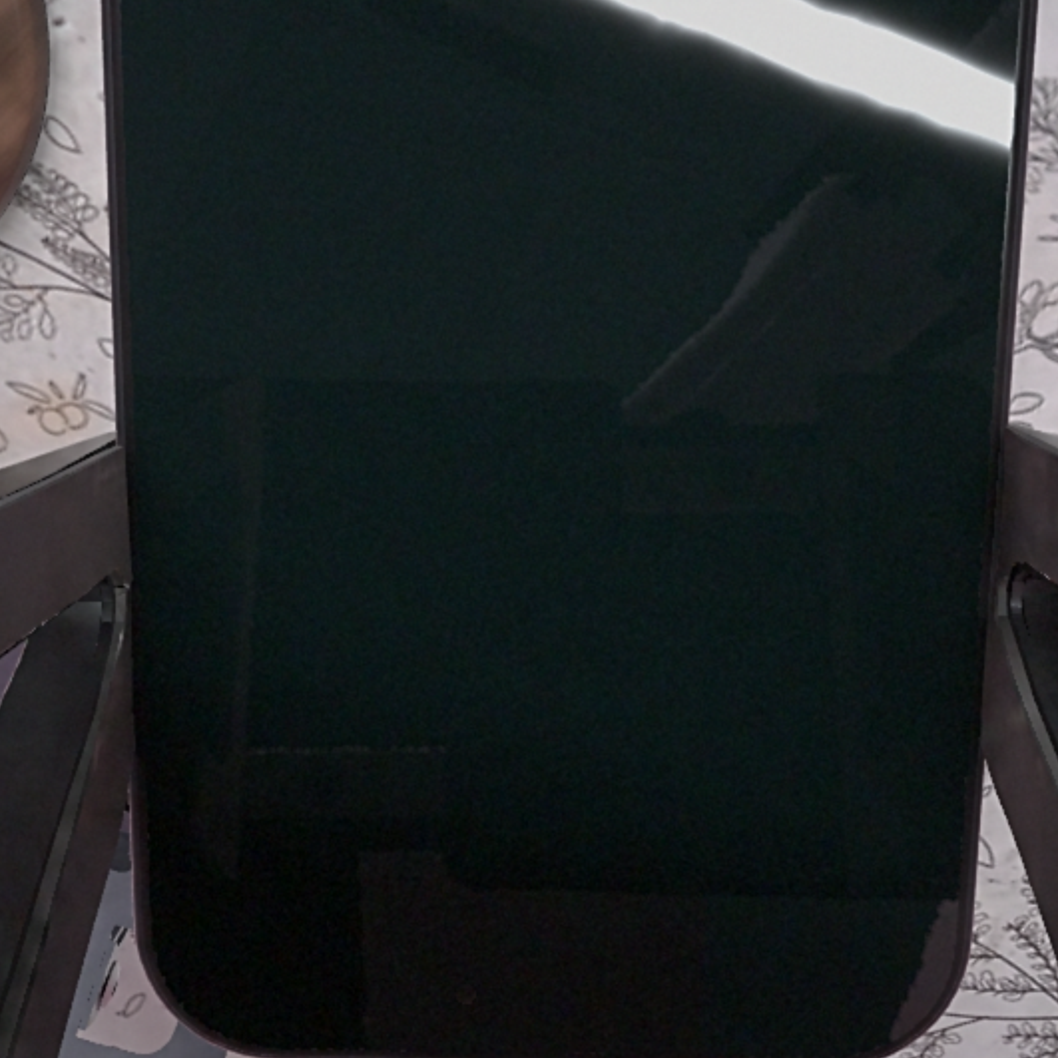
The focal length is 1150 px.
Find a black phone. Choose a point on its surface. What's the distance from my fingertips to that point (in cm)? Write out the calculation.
Where the fingertips would meet: pixel (552, 509), depth ≈ 10.2 cm
Black phone: pixel (546, 60), depth ≈ 8.8 cm
Ahead = object depth - fingertip depth = 8.8 - 10.2 = -1.4 cm
Right of the fingertips ≈ -0.1 cm
Down from the fingertips ≈ -3.5 cm
Distance = sqrt(ahead^2 + right^2 + down^2) = sqrt((-1.4)^2 + (-0.1)^2 + (-3.5)^2) = 3.8 cm
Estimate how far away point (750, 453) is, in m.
0.092
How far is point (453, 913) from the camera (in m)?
0.097
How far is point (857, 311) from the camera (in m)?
0.090
